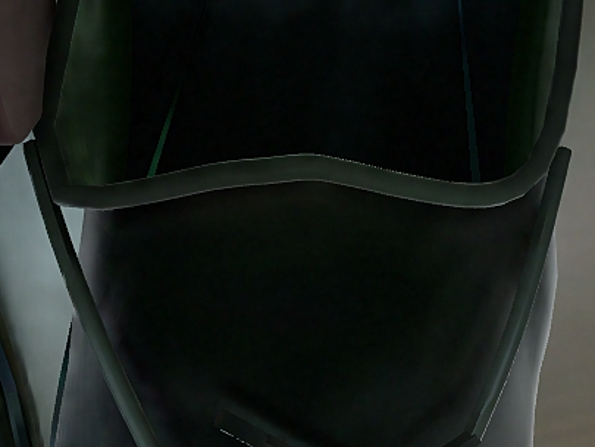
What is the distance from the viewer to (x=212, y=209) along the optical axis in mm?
122

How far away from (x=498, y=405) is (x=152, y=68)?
0.084 metres

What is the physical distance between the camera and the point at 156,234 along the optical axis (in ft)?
0.412

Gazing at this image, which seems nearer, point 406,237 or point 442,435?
point 406,237

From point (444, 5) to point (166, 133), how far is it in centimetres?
5.6

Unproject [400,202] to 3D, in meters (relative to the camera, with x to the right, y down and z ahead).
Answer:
(0.012, -0.002, 0.124)

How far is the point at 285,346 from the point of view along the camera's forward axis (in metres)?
0.130

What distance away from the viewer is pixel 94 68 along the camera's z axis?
0.545ft

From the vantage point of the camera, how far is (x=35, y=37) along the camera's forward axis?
0.441ft

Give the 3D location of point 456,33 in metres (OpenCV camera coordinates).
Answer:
(0.029, -0.035, 0.192)

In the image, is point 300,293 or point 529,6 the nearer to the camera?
point 300,293

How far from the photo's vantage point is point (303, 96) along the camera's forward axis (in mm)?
190

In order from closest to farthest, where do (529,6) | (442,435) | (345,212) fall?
(345,212) → (442,435) → (529,6)

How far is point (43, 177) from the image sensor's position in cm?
13.3

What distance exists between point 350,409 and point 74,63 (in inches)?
2.32

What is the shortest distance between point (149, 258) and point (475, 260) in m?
0.040

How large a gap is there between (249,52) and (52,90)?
59 mm

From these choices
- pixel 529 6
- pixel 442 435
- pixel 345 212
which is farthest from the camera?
pixel 529 6

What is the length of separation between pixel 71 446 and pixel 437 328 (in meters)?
0.065

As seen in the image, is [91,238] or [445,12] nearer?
[91,238]

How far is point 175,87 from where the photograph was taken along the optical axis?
19.5cm

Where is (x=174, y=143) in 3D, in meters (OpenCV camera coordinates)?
(-0.023, -0.015, 0.197)

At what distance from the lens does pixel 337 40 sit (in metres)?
0.187
